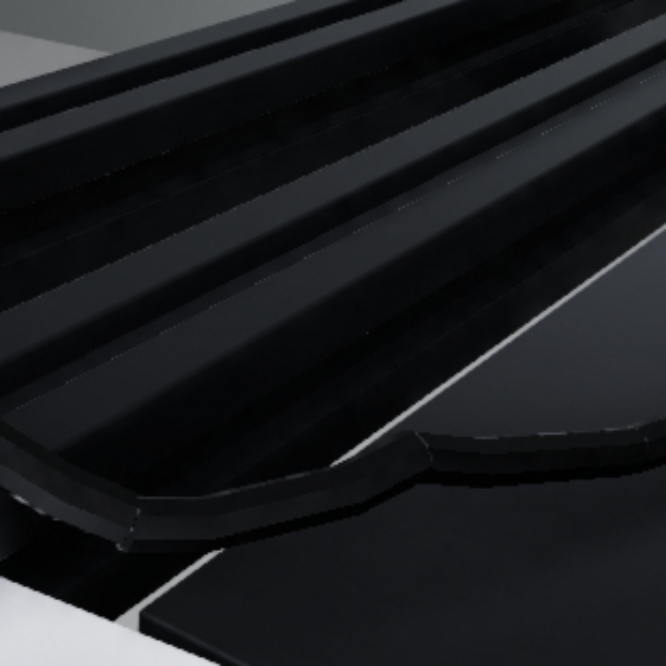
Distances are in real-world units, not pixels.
measured distance the point at 371,457 to the point at 448,5: 221 mm.
measured distance the point at 215,602 to the point at 213,388: 27 mm.
measured distance the point at 13,559 to the point at 56,318: 36 mm.
